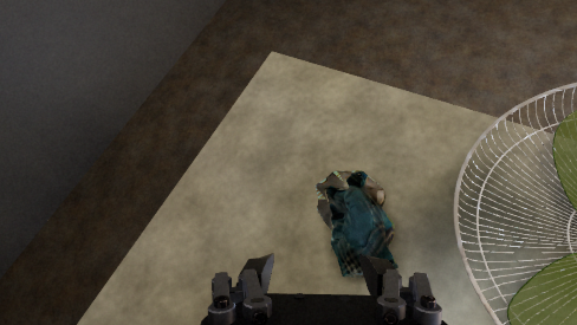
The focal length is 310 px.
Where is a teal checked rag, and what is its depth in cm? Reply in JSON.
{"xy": [354, 213], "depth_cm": 43.7}
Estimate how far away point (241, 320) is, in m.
0.115
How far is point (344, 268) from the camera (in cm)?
41.5
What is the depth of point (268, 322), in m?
0.115
